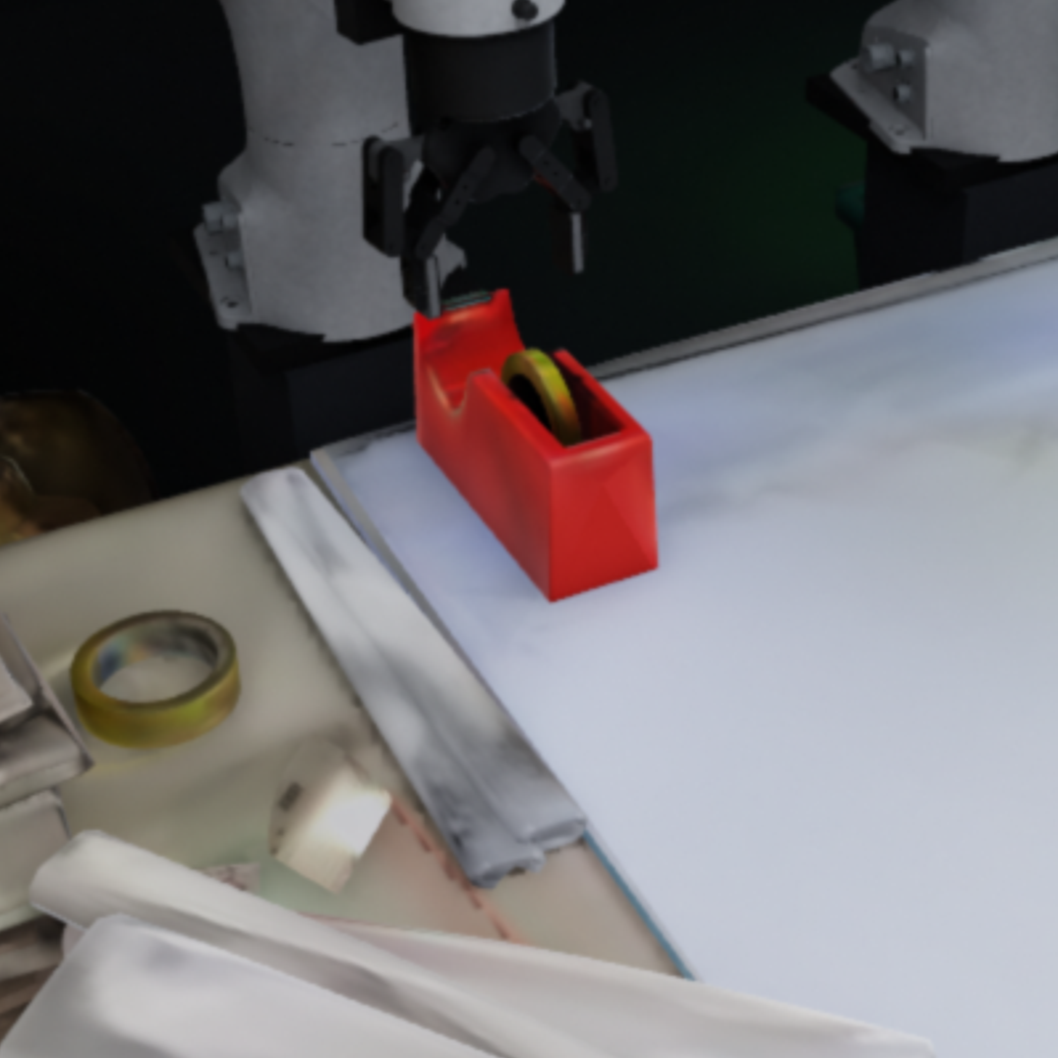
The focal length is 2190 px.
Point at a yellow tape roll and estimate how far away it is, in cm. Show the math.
Pixel: (144, 627)
Edges: (74, 693), (238, 666)
Size in the image = √((238 − 74)² + (693 − 666)²) = 166 px
Actual size ≈ 8.8 cm
Depth = focal length × actual size / size in the image = 2190 × 8.8 / 166 = 116.1 cm
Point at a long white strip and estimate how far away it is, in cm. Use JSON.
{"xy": [375, 635], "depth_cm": 122.4}
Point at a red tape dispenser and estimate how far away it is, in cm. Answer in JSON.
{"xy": [550, 489], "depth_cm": 121.5}
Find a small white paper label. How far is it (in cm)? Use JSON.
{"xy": [319, 810], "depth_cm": 111.0}
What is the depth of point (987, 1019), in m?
0.98
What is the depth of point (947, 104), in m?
1.70
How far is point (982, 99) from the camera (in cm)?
169.3
